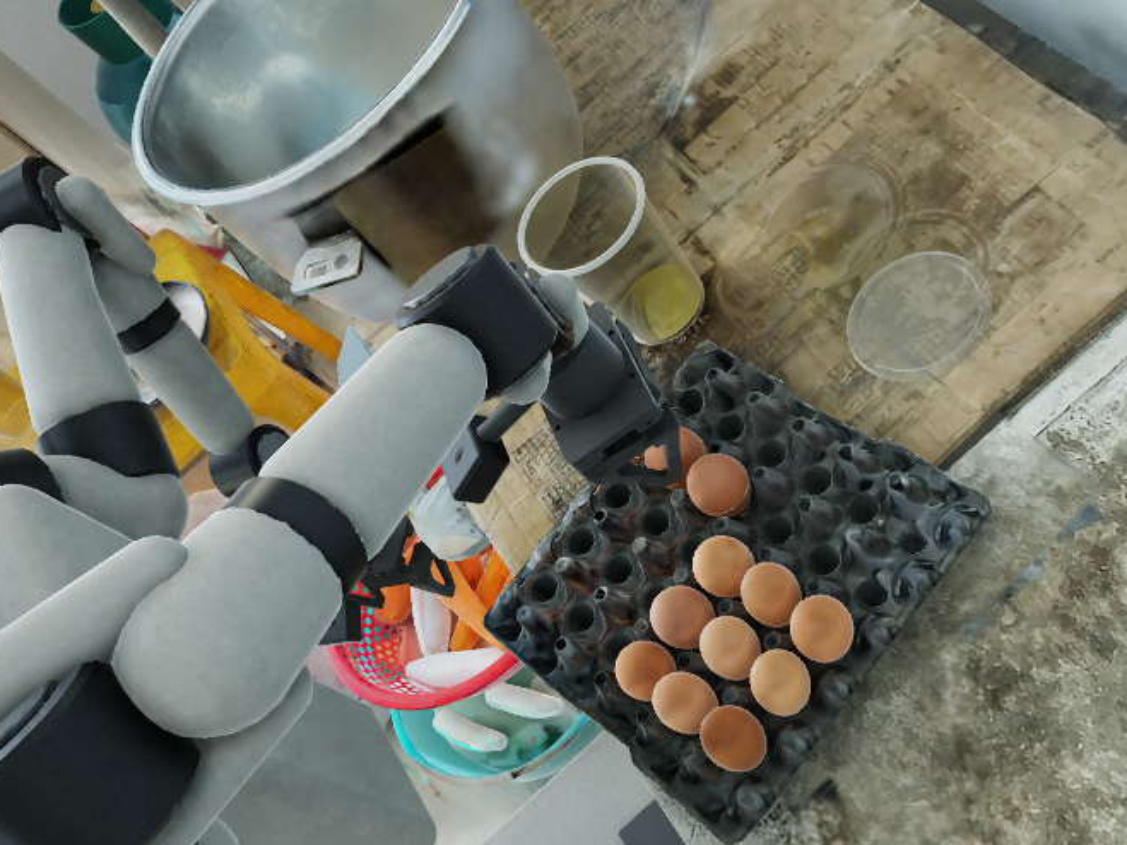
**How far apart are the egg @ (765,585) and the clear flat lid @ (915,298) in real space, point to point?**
28.4 cm

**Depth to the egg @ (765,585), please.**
86.6 cm

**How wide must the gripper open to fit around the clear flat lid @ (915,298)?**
11.2 cm

